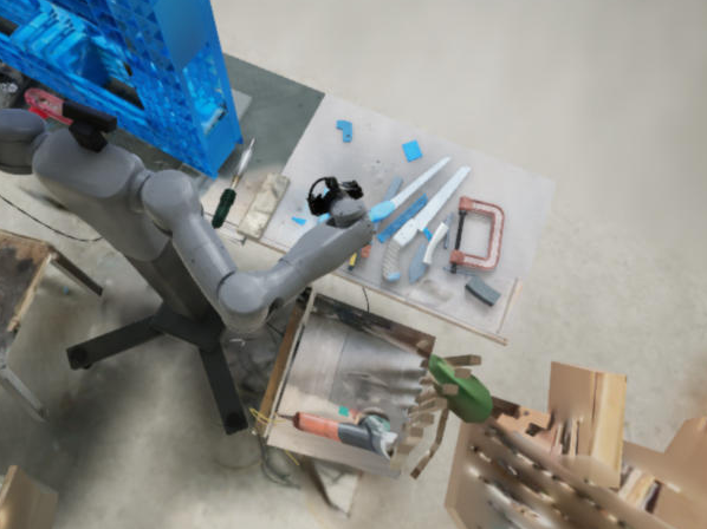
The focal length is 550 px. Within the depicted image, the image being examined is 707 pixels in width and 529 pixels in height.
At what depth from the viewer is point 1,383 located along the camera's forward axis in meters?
1.904

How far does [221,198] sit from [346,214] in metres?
0.596

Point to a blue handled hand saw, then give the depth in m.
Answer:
[388,206], 1.677 m

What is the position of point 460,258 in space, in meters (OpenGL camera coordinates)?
(0.320, 0.019, -1.654)

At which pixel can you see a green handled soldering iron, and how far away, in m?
(219, 219), 1.644 m

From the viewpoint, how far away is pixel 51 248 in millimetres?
1952

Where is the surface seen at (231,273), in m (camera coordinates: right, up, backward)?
(-0.251, -0.018, -1.133)

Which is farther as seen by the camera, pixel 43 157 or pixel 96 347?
pixel 96 347

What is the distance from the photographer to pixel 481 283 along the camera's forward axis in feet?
5.325

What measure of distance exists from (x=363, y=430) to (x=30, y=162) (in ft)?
3.854

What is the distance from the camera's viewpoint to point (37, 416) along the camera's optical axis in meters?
2.162

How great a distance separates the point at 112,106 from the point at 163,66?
479 mm

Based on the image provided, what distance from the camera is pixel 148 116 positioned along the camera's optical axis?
1552mm

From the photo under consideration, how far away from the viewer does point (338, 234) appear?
1.194 m

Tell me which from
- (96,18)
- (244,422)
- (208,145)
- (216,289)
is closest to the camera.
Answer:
(216,289)

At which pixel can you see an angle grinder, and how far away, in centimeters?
[363, 435], 172.4 centimeters

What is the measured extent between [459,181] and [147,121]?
0.957m

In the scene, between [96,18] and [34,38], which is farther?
[34,38]

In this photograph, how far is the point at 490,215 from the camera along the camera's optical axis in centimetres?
173.0

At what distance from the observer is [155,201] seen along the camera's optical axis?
115.5 centimetres

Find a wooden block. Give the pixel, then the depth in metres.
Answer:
(267, 203), 1.680 metres

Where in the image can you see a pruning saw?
[393,267]
